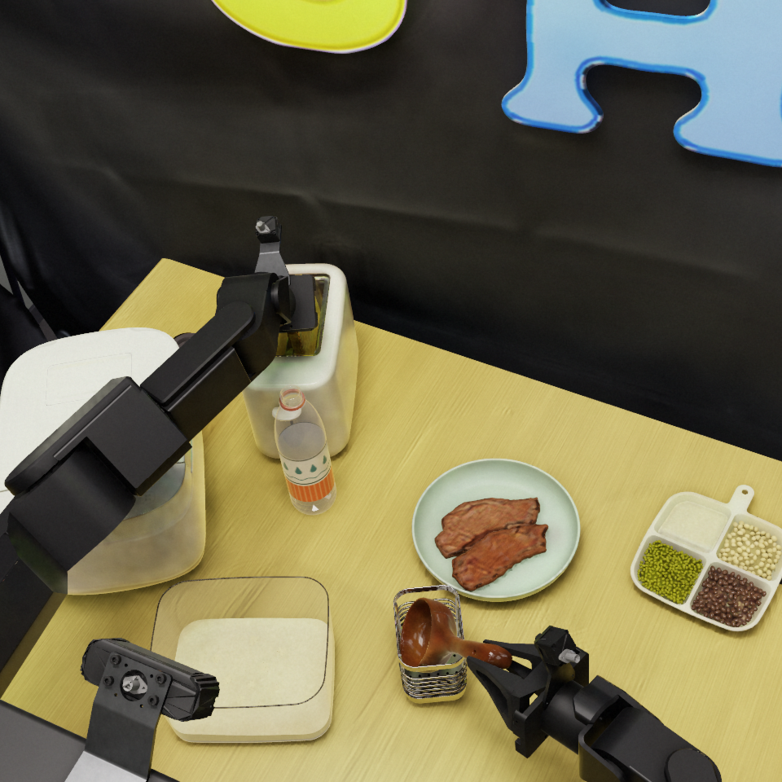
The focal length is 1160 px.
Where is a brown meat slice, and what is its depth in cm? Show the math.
Position in the image: (473, 563)
Endpoints: (454, 578), (547, 525)
Size in pixels = √((547 − 454)² + (578 − 525)²) = 107 px
True size ≈ 13.9 cm
Distance = focal length × true size ÷ size in pixels = 1160 × 13.9 ÷ 107 = 150.7 cm
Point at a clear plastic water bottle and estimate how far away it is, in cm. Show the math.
Position in the image: (297, 412)
Endpoints: (279, 455), (327, 443)
Size in pixels = √((327 − 279)² + (455 − 443)²) = 49 px
True size ≈ 6.1 cm
Distance = focal length × true size ÷ size in pixels = 1160 × 6.1 ÷ 49 = 144.4 cm
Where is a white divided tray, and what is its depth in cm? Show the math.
Position in the image: (736, 505)
Endpoints: (655, 518), (780, 581)
Size in pixels = √((780 − 655)² + (581 − 518)²) = 140 px
True size ≈ 16.1 cm
Distance = focal length × true size ÷ size in pixels = 1160 × 16.1 ÷ 140 = 133.4 cm
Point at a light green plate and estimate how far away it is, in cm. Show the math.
Position in the image: (531, 573)
Endpoints: (412, 530), (579, 530)
Size in pixels = 579 − 412 = 167 px
True size ≈ 20.8 cm
Distance = focal length × true size ÷ size in pixels = 1160 × 20.8 ÷ 167 = 144.5 cm
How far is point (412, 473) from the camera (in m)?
1.550
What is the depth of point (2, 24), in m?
1.613
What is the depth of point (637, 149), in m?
1.424
